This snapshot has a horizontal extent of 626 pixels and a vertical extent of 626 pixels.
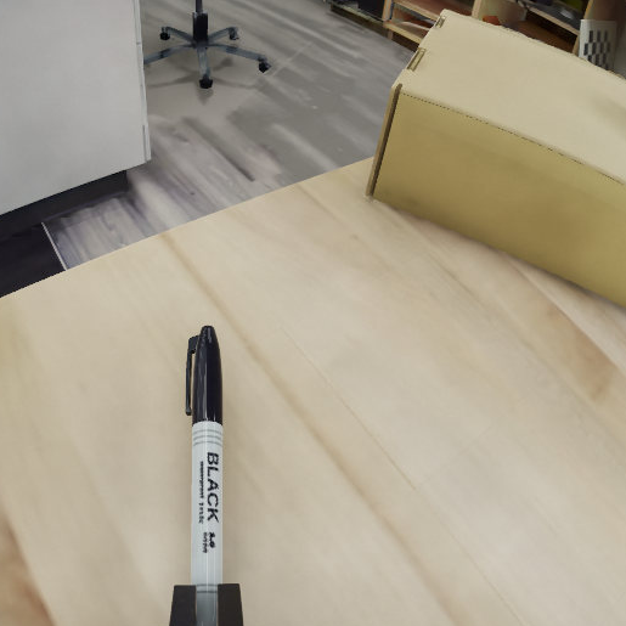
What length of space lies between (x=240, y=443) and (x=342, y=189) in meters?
0.21

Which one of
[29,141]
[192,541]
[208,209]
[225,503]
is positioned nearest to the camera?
[192,541]

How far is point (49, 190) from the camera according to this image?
1408 millimetres

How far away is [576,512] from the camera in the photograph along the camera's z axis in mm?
234

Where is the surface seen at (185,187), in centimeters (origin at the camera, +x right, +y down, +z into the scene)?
(-43.6, -43.7, 170.7)

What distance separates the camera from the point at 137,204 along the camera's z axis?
1.62 meters

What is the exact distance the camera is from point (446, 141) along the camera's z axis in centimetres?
31.0

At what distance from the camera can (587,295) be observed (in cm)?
33.9

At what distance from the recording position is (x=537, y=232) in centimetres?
32.8

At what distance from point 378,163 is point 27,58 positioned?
1.21 m

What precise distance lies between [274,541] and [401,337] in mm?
134

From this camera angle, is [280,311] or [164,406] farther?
[280,311]

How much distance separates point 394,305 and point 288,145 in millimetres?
1798

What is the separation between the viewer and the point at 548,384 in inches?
11.14

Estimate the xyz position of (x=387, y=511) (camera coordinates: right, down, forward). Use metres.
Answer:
(0.036, 0.089, 0.222)

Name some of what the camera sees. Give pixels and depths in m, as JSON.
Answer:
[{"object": "brown cardboard box", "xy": [545, 175], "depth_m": 0.298}]

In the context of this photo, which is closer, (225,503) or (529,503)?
(225,503)

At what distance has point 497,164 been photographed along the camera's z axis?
1.006ft
